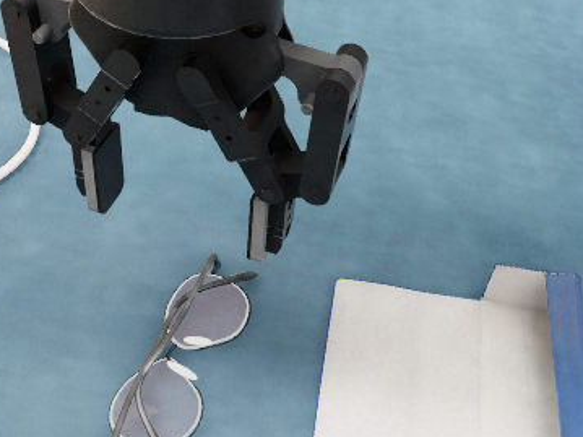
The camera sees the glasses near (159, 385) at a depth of 48 centimetres.
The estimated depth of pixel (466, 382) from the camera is 50 centimetres.
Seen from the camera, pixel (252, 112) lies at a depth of 35 centimetres.
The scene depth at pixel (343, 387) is 49 centimetres.
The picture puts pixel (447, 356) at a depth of 51 centimetres.
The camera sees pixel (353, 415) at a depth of 48 centimetres.
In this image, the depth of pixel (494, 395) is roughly 49 centimetres.
